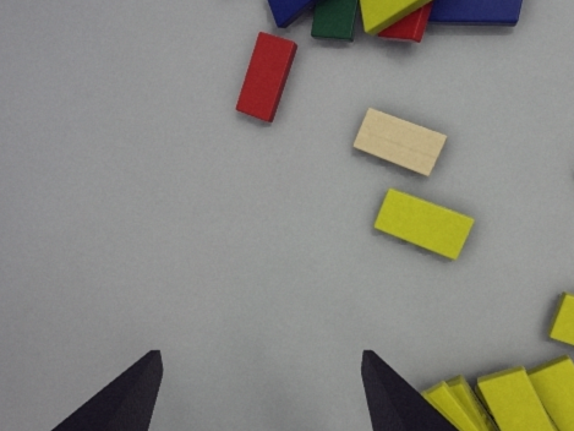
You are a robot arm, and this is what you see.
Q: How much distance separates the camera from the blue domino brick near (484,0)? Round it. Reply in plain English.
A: It's roughly 8 inches from the lens.
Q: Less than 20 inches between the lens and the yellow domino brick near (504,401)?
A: yes
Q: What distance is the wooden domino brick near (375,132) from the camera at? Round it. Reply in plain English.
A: Approximately 9 inches.
